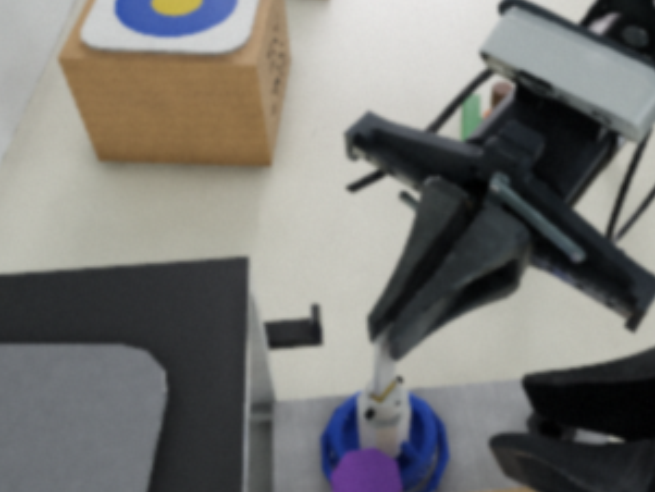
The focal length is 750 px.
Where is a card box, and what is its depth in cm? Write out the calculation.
Position in the image: (207, 116)
Opposite edges: (58, 55), (291, 64)
Apparent size = √((291 - 58)² + (64 - 55)²) = 233 px
True size ≈ 19.3 cm
Depth = focal length × true size / apparent size = 750 × 19.3 / 233 = 62.1 cm
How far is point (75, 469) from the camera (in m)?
0.270
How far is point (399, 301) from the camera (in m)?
0.313
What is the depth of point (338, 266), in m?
0.552
